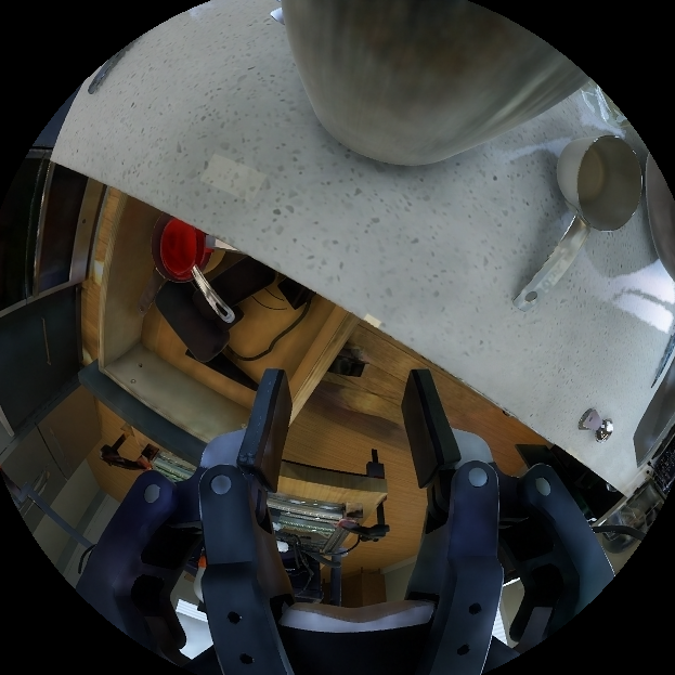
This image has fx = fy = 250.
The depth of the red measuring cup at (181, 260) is 9.7 inches.
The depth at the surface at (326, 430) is 53.5 inches.
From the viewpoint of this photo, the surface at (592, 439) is 7.1 inches away.
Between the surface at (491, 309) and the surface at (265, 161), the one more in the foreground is the surface at (265, 161).
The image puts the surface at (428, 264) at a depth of 4.6 inches.
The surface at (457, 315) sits 5.0 inches from the camera.
